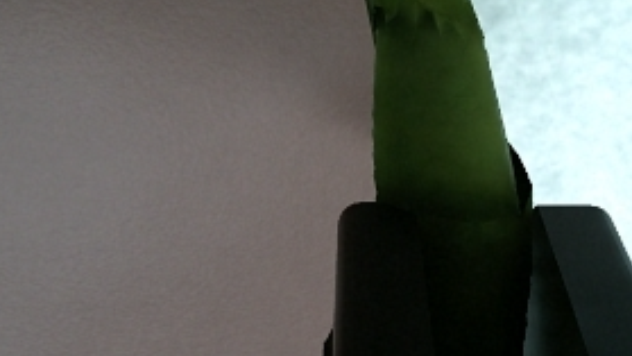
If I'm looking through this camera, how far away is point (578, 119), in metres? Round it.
The depth is 0.28 m.
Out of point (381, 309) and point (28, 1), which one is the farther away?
I think point (28, 1).
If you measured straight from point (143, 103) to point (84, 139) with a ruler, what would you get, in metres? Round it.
That's roughly 0.02 m.
